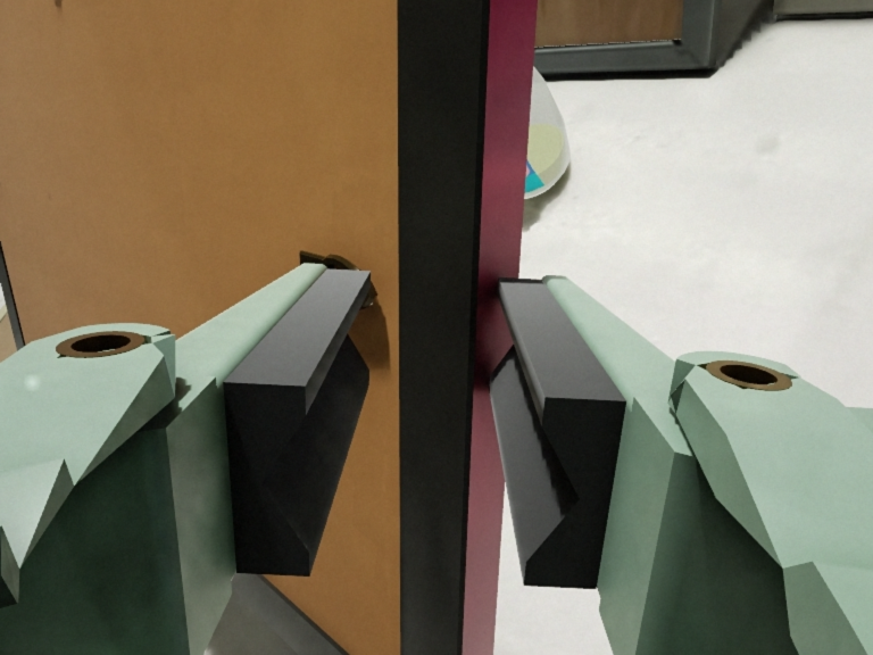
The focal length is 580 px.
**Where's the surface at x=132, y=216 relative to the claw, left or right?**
left

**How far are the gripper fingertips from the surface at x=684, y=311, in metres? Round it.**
approximately 0.24 m

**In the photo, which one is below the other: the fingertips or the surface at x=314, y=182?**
the fingertips

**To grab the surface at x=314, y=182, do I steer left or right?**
left

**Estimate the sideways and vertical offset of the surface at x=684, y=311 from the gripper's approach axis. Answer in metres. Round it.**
right 0.13 m and down 0.05 m

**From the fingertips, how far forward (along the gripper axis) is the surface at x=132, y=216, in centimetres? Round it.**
approximately 9 cm

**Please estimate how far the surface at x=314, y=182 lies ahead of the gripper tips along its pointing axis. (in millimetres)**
approximately 26 mm

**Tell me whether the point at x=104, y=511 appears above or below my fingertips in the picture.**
below

